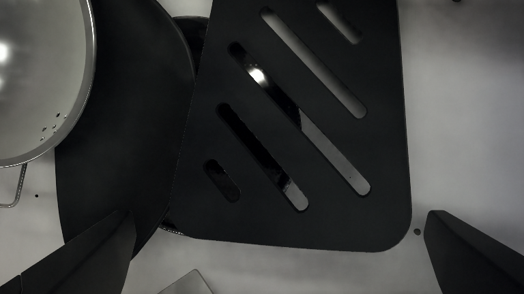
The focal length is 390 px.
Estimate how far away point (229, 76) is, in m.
0.139
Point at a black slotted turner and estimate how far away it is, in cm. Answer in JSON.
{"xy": [377, 141], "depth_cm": 12.2}
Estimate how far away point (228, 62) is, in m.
0.140
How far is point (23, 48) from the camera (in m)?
0.174
